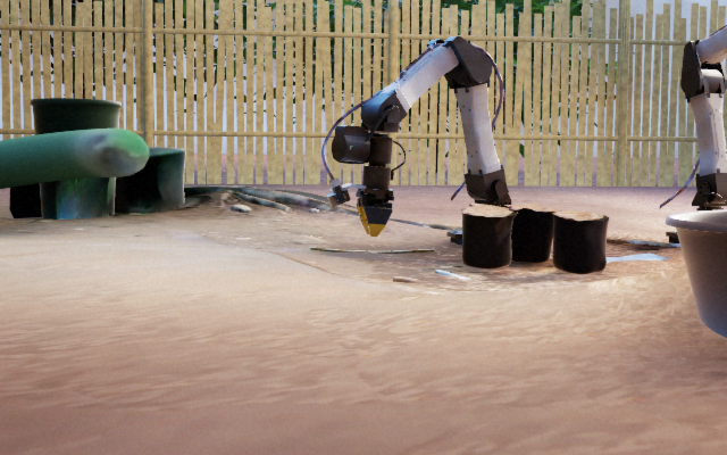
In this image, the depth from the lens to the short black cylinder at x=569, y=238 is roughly 1.66 meters.
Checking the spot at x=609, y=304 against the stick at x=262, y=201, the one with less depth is the spot at x=609, y=304.
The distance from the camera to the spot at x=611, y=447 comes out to 0.68 meters.
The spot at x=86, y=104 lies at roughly 2.19 meters from the camera.
